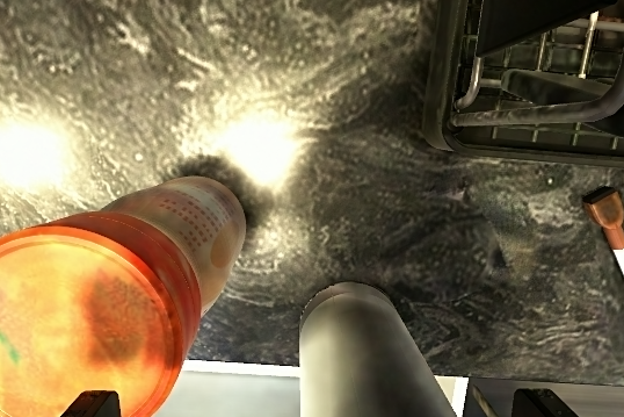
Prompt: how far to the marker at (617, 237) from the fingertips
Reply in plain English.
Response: Around 291 millimeters, I'd say.

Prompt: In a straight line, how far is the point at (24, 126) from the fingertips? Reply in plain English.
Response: About 281 millimeters from the point at (24, 126).

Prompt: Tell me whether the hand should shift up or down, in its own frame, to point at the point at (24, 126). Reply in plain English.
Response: In the gripper's own frame, the vertical direction toward the point at (24, 126) is up.

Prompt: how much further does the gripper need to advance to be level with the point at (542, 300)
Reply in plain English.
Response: The point at (542, 300): 199 millimeters.

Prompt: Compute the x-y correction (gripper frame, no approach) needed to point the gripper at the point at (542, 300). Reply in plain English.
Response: It's 181 millimeters to the right and 59 millimeters down in the gripper's frame.

